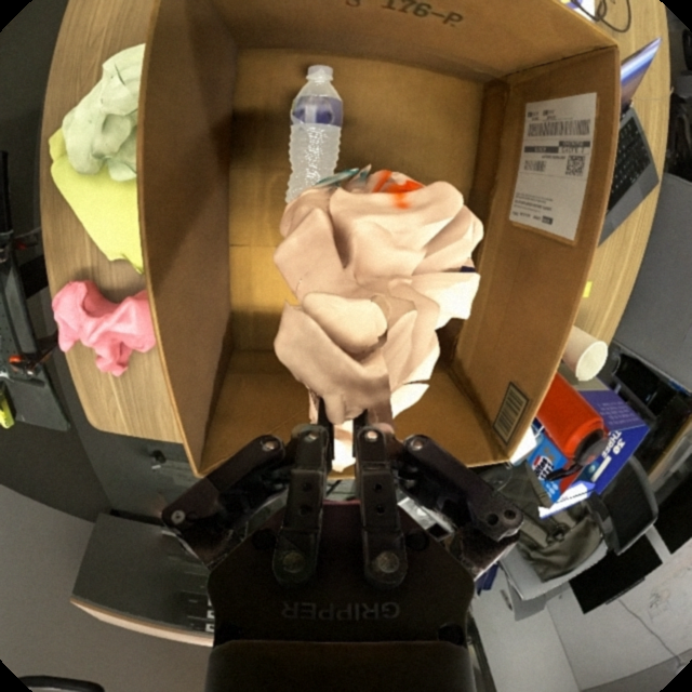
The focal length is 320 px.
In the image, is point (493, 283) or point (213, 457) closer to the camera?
point (213, 457)

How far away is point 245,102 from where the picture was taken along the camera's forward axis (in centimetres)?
32.4

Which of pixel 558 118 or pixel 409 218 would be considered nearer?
pixel 409 218

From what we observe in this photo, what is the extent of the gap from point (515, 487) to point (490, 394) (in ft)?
3.199

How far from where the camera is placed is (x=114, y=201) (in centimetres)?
35.9

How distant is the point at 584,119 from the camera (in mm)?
184

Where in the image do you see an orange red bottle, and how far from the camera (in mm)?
(555, 414), 449 mm

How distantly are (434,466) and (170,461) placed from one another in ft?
6.219

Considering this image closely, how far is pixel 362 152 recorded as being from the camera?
0.379m

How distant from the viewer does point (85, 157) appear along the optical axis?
288 millimetres

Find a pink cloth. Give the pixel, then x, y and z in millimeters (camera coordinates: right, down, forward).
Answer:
(85,310), at (-398, -54, 378)

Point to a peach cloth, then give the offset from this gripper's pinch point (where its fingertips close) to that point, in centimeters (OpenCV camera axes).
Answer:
(373, 248), offset (1.8, -8.5, 0.9)

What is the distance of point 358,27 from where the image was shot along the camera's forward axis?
0.737 ft

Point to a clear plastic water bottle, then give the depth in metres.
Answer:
(323, 103), 0.292 metres

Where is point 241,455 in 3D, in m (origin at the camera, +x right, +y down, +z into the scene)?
(-0.041, 0.043, 0.118)

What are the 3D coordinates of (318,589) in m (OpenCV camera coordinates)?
(-0.008, 0.070, 0.074)

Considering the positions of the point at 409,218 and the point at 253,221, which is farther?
the point at 253,221

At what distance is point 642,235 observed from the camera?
47.9 centimetres

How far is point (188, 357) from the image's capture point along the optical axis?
0.271m

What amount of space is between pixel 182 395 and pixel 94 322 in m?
0.269

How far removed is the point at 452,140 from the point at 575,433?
1.566 feet
